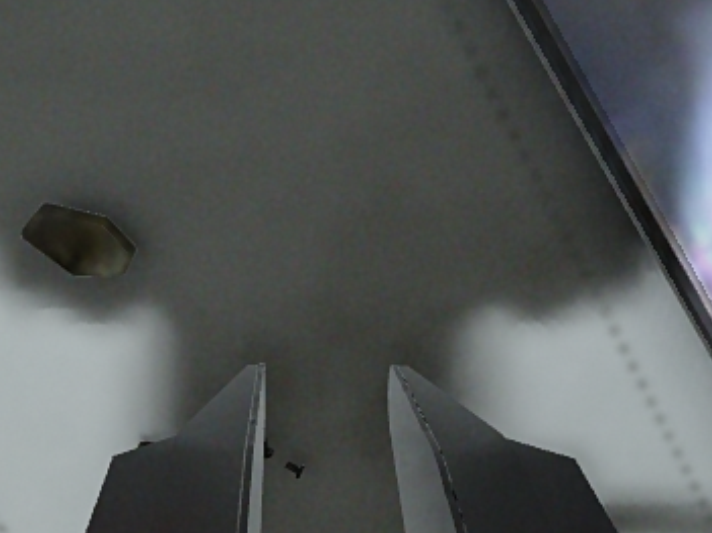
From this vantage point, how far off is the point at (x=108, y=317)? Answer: 131 mm
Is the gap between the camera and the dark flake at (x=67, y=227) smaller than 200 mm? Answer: yes
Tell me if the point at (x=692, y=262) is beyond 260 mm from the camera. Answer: no
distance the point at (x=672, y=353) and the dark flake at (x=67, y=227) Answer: 89 mm
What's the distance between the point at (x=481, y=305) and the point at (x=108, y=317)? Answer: 54 mm
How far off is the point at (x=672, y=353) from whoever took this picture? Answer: 138 mm
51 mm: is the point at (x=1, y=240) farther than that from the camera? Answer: yes
